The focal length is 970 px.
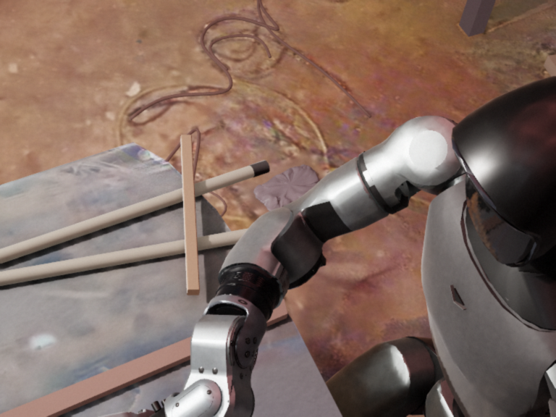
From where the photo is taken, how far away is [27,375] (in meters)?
1.033

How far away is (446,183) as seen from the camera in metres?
0.908

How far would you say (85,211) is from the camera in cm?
118.9

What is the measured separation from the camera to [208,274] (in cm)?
115.2

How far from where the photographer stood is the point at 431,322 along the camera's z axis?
38.61 inches

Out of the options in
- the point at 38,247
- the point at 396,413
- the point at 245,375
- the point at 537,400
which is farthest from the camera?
the point at 396,413

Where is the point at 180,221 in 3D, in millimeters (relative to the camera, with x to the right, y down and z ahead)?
(-120, 16, 1198)

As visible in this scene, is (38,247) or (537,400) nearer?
(537,400)

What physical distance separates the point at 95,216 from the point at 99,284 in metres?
0.104

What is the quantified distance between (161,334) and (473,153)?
514mm

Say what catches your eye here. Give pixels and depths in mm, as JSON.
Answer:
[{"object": "dusty-pink strip", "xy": [100, 383], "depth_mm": 1029}, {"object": "pale dowel", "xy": [19, 247], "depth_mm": 1121}]

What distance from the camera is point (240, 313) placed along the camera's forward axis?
2.980 feet

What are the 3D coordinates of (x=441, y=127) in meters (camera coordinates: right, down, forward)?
(0.153, -0.075, 0.904)

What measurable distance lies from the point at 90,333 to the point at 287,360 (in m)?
0.222

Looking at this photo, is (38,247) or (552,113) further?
(38,247)

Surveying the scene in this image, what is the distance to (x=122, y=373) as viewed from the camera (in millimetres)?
1040

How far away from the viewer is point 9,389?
102.0cm

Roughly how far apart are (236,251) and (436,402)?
0.345 meters
